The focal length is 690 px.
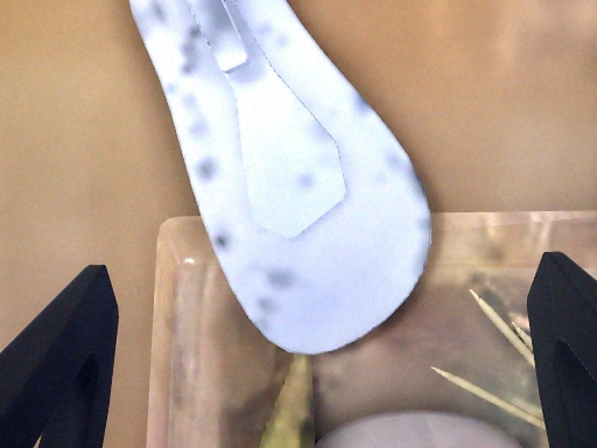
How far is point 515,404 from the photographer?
0.167 metres

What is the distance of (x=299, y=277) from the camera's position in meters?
0.152

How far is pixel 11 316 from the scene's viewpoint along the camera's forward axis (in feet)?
0.555

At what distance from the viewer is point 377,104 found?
0.155 m

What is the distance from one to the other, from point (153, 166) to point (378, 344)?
0.068 m

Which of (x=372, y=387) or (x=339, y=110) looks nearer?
(x=339, y=110)

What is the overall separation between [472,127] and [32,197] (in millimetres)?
104

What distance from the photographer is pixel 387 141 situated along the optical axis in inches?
5.78

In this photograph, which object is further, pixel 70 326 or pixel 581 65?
pixel 581 65

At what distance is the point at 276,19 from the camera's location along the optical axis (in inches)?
5.61

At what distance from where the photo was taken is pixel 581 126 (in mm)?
157

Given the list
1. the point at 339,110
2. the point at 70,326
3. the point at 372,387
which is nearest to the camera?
the point at 70,326

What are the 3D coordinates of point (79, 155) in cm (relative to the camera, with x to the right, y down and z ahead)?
(-5.1, -1.6, 15.8)

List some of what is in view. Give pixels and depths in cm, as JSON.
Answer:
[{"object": "speckled white sandal sole", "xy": [268, 214], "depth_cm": 14.8}, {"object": "wooden sticks", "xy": [450, 377], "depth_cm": 16.3}, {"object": "wooden stick", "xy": [515, 340], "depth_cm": 16.0}]

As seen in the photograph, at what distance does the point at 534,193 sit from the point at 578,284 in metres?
0.060

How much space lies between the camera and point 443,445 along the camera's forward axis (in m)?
0.150

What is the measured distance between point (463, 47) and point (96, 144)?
0.086 metres

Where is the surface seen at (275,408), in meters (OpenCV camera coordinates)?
(-0.005, 0.044, 0.164)
